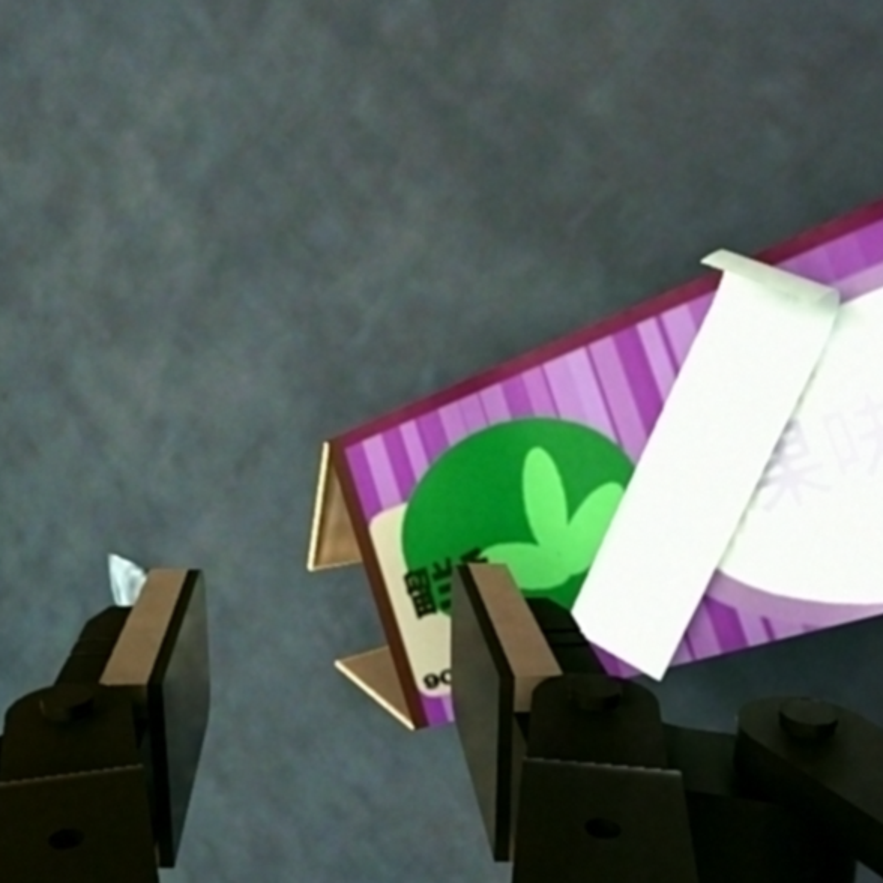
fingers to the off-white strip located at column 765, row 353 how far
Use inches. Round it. Roughly 3 inches.
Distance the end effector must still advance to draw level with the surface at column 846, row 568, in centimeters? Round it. Roughly 2 centimeters.
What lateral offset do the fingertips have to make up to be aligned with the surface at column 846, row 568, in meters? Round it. Right 0.08 meters.
